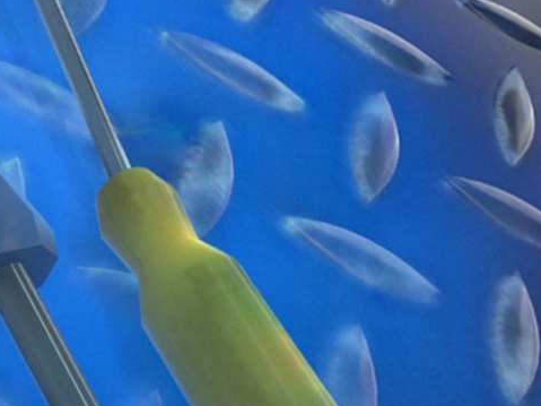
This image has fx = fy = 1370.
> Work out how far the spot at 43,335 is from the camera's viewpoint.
180 mm
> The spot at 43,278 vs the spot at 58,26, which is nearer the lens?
The spot at 43,278
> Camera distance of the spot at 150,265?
199 mm
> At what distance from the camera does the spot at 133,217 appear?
201 mm
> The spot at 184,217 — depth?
205 mm
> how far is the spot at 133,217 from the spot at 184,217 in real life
8 mm
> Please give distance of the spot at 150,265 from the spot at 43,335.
24 mm
